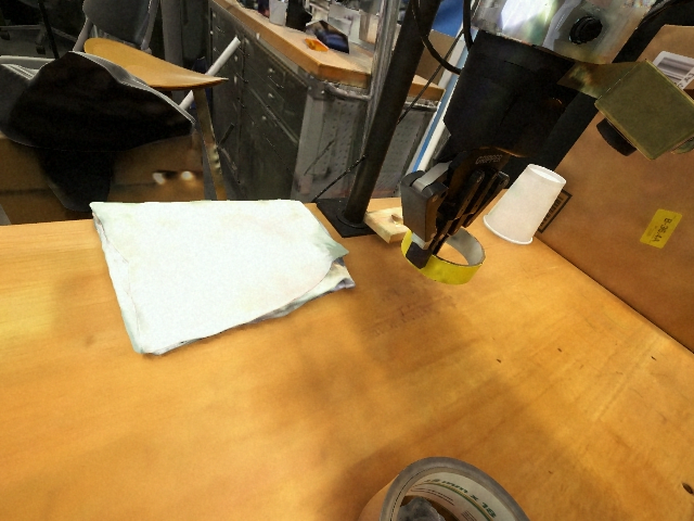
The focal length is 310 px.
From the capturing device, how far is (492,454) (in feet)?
0.772

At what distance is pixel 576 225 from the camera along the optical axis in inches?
19.56

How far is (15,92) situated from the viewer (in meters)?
0.470

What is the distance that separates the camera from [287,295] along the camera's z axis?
283 mm

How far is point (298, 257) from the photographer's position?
1.035ft

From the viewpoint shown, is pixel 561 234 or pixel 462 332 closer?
pixel 462 332

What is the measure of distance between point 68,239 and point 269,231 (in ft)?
0.583

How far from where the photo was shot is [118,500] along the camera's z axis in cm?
16.4

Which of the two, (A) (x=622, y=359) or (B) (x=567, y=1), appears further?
(A) (x=622, y=359)

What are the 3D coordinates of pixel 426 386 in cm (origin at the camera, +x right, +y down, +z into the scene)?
(6.8, 10.7, 26.5)

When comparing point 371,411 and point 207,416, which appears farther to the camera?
point 371,411

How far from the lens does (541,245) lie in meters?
0.538

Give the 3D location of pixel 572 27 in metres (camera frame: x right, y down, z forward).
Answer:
(0.112, -0.116, 0.155)

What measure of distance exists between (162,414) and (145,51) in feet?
4.708

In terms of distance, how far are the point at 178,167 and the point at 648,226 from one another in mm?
847

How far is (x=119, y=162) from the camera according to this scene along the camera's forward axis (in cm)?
61.6

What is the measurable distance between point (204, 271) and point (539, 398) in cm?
32.5
